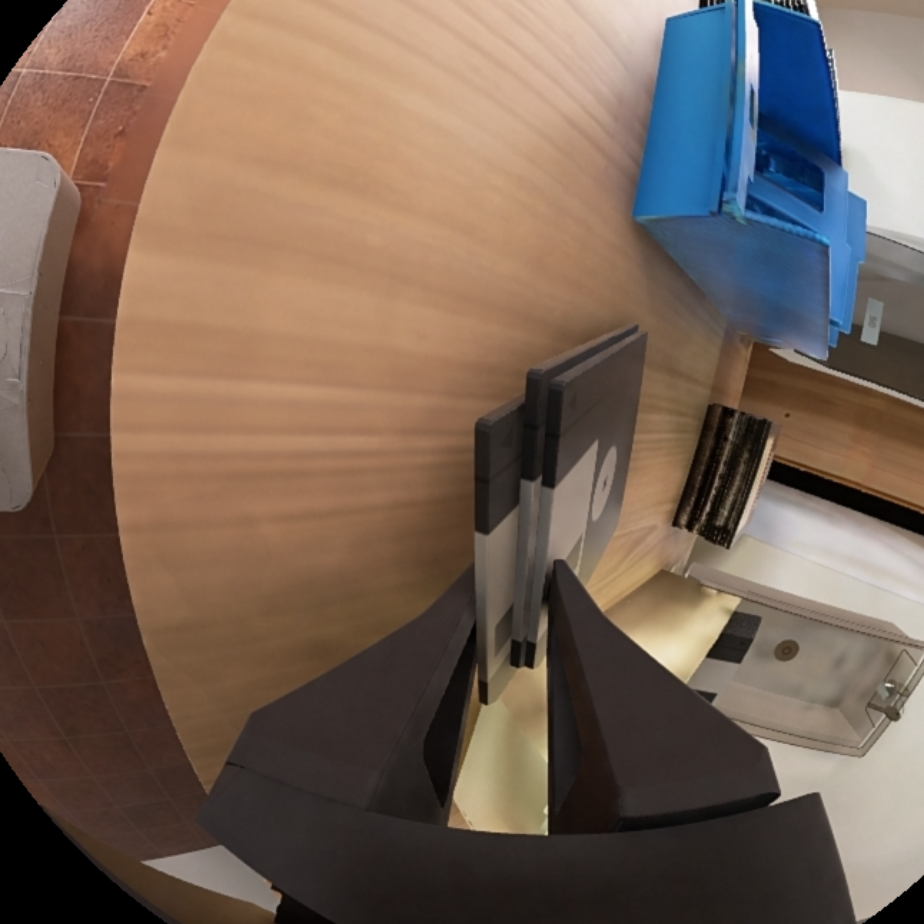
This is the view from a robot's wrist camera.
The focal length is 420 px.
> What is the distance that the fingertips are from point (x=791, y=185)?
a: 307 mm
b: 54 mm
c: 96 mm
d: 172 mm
a
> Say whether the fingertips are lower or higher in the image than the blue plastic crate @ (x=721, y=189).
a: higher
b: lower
b
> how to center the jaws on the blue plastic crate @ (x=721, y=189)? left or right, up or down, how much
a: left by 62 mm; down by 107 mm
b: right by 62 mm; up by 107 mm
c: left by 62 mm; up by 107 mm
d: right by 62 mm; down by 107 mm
b
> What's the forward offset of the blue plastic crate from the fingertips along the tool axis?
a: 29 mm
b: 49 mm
b
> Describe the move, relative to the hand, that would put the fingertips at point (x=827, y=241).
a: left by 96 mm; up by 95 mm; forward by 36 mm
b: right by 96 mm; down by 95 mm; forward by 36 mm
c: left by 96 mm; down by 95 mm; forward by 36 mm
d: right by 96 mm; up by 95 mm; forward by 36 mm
d
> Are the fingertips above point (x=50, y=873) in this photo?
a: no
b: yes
b
